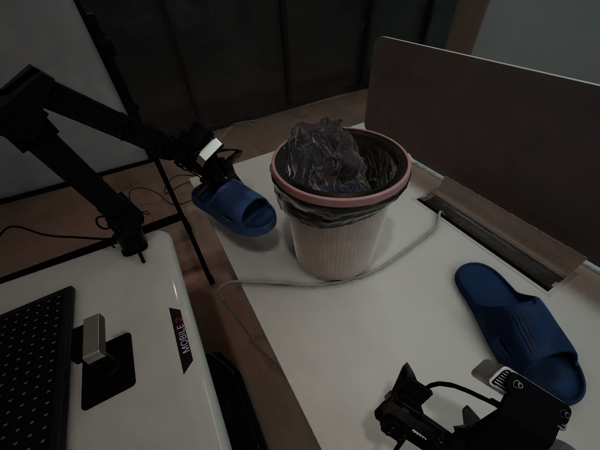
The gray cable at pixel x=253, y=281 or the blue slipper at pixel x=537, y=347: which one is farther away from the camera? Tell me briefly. That would be the gray cable.
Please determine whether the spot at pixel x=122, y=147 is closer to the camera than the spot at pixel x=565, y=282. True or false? False
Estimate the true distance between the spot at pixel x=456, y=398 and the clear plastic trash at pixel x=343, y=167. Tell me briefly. Approximately 42.0 cm.
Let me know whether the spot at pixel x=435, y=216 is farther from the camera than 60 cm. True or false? True
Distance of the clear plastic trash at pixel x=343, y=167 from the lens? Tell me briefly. Roughly 41.8 cm.
